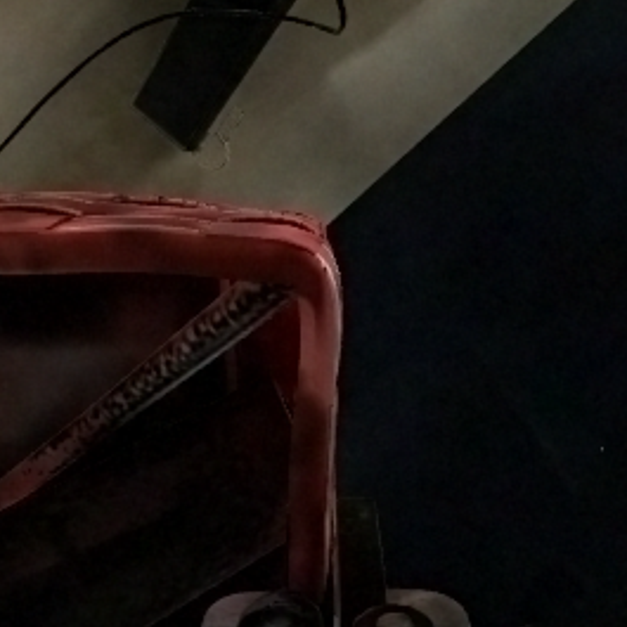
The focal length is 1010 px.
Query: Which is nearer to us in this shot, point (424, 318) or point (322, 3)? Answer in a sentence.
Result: Between point (424, 318) and point (322, 3), the one closer to the camera is point (424, 318).
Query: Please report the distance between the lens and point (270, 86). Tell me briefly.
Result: The camera is separated from point (270, 86) by 98.3 cm.
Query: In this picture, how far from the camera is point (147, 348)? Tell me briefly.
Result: Measured from the camera, point (147, 348) is 22.3 cm away.
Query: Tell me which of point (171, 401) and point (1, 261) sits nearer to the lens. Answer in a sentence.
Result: In this photo, of point (171, 401) and point (1, 261), the one closer to the camera is point (1, 261).
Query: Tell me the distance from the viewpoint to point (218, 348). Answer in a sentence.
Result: In this image, the depth of point (218, 348) is roughly 18.3 cm.
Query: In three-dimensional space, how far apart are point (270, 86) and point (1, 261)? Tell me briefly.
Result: Point (270, 86) and point (1, 261) are 87.1 cm apart.
